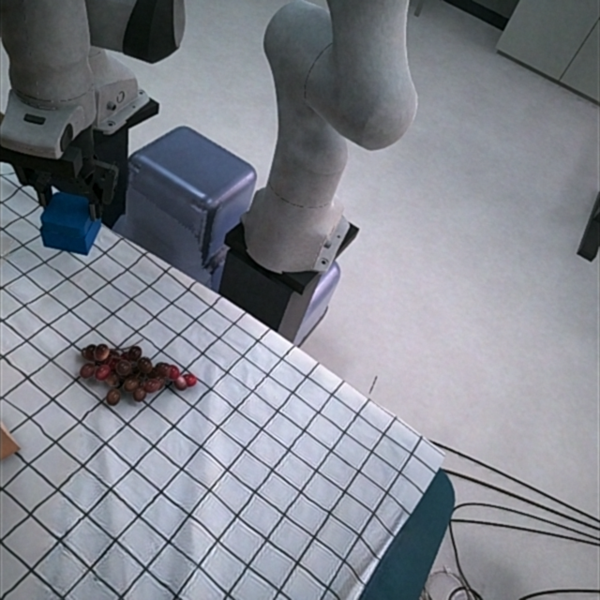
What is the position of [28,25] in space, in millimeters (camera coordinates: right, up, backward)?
(-264, 267, -545)

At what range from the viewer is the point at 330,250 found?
1.014 metres

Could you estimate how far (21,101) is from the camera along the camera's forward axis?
61.7 cm

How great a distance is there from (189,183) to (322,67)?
417 mm

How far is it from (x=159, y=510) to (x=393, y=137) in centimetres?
54.9

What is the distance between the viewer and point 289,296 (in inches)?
38.21

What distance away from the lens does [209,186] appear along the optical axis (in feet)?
3.448

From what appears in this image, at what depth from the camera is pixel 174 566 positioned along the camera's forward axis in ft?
2.130

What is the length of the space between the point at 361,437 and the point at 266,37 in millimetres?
578

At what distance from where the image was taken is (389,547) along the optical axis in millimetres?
734

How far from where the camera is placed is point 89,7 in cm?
61.3

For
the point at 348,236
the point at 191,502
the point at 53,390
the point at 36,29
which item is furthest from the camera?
the point at 348,236

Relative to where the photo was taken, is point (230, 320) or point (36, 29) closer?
point (36, 29)

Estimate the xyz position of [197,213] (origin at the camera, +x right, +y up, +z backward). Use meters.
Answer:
(-0.190, 0.160, -1.037)

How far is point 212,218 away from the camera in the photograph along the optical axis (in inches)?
41.46

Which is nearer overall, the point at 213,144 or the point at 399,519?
the point at 399,519

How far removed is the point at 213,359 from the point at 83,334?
19.0cm
